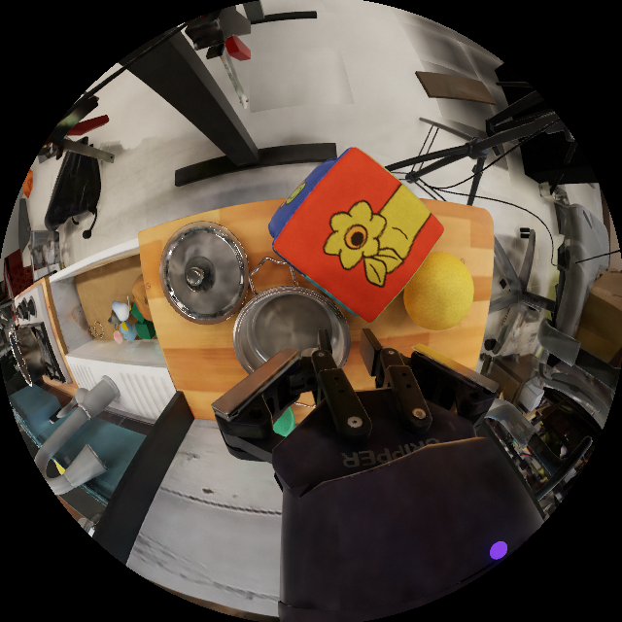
the depth at the silver pot lid seen at (219,271)? About 0.184 m.
Camera distance of the colourful toy cube seen at (328,237)? About 0.108 m.
how far away is the light stand seen at (475,150) from the camera in this shot About 0.271 m.
Let me know the depth of the surface at (317,242). About 0.108 m.
Determine whether the chair seen at (554,338) is positioned farther from the camera than the plush toy seen at (120,312). Yep.
Does the surface at (254,325) appear closer to the camera than the surface at (293,143) in this picture? Yep.
Is the surface at (293,145) more remote from the camera than the surface at (221,284)? Yep.
